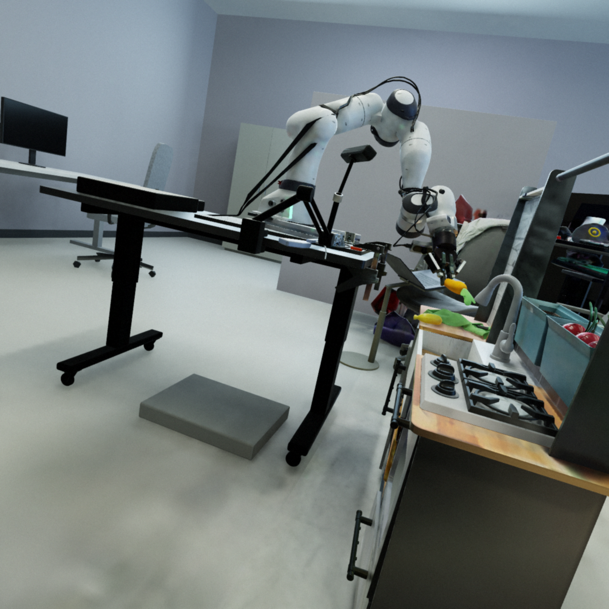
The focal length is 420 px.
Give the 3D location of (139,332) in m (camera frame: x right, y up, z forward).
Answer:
(-0.920, -0.155, 2.357)

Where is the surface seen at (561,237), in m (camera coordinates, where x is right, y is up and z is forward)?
(1.578, 0.413, 2.593)

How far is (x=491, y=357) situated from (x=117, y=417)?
49.42 inches

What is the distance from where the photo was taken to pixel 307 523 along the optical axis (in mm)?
1190

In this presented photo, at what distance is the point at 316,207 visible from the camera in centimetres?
114.3

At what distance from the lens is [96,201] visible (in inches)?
56.77

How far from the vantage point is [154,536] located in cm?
104.3

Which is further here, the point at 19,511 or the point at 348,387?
the point at 348,387

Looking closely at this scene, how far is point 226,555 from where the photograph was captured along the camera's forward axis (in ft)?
3.38

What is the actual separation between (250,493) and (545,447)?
880 mm

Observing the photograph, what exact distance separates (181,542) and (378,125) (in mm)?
1472

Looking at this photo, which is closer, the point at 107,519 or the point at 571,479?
the point at 571,479

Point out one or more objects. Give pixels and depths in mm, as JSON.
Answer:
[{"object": "grey tap", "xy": [484, 301], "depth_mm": 1140}]

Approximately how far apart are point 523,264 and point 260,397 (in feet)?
3.58

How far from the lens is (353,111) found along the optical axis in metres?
1.48

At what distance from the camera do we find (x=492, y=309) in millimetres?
1553

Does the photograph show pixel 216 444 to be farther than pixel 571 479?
Yes

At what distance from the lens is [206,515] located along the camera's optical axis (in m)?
1.15
